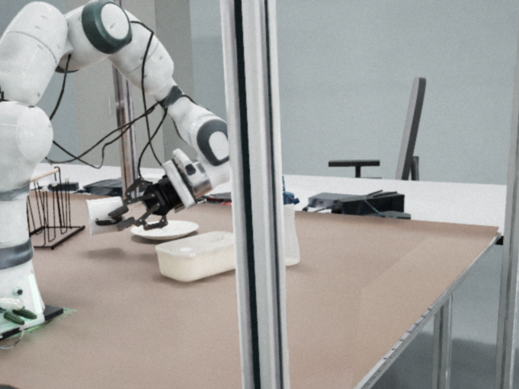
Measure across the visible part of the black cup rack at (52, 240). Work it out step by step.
Actual size: about 19.5 cm
Edges: (38, 174), (61, 243)
Size in the image = sqrt((61 - 38)^2 + (243 - 174)^2) = 73 px
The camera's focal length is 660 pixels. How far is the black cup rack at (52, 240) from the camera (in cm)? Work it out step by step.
Distance from the camera = focal length * actual size / size in the image = 660 * 19.5 / 73 = 176.3 cm
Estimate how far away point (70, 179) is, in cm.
299.4
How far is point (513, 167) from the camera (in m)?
1.572
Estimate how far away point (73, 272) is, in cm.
150.2
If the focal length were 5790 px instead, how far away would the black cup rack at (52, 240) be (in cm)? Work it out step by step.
Distance from the camera = focal length * actual size / size in the image = 5790 * 19.5 / 73 = 1546.6 cm
